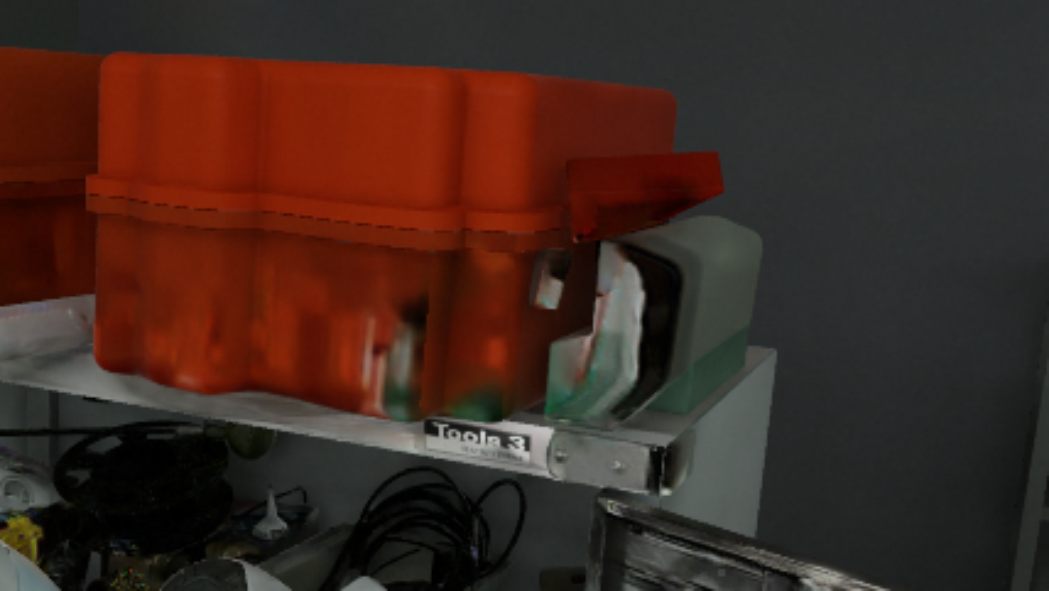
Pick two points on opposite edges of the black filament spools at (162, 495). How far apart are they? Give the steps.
Physical size ≈ 19.8 cm
Endpoints: (58, 495), (232, 495)
Apparent size = 232 − 58 = 174 px
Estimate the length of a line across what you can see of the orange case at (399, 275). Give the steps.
Physical size ≈ 24.0 cm
Endpoints: (390, 421), (412, 66)
Apparent size = √((412 − 390)² + (421 − 66)²) = 356 px
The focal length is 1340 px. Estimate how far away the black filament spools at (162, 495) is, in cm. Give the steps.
Distance from the camera = focal length × physical size / apparent size = 1340 × 19.8 / 174 = 152.5 cm
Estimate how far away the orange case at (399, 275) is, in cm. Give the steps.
Distance from the camera = focal length × physical size / apparent size = 1340 × 24.0 / 356 = 90.3 cm
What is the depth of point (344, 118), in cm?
91.0
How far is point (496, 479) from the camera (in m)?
1.480
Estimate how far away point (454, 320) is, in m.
0.929
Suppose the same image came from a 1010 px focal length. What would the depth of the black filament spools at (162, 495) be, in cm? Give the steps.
Distance from the camera = focal length × physical size / apparent size = 1010 × 19.8 / 174 = 114.9 cm
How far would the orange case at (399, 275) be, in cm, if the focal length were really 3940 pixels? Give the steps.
Distance from the camera = focal length × physical size / apparent size = 3940 × 24.0 / 356 = 265.6 cm
